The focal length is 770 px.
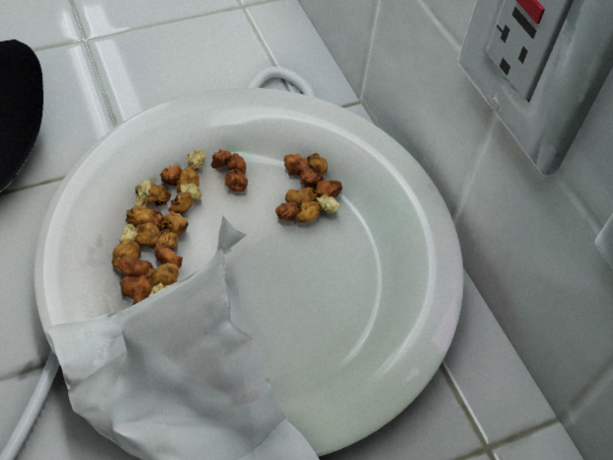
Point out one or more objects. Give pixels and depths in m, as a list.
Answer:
- white paper napkin [178,385]: 0.314 m

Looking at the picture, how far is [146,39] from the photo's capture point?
498mm

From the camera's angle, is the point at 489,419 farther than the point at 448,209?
No

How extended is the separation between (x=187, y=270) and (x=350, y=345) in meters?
0.090

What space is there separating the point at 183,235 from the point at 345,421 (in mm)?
129

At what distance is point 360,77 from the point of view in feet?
1.533

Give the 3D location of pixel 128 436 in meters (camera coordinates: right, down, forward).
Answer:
(-0.072, 0.084, 0.313)

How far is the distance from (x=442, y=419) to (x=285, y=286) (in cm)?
9.8

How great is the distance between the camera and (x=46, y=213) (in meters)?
0.375

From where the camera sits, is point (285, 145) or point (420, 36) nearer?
point (420, 36)

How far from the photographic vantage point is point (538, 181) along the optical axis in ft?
1.070

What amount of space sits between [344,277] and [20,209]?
0.589ft

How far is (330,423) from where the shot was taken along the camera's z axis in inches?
13.25

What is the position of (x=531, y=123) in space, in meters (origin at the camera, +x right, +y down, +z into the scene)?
(0.090, -0.043, 0.308)

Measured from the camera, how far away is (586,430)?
1.142ft

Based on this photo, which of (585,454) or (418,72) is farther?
(418,72)

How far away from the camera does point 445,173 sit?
0.401m

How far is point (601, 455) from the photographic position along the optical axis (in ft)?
1.124
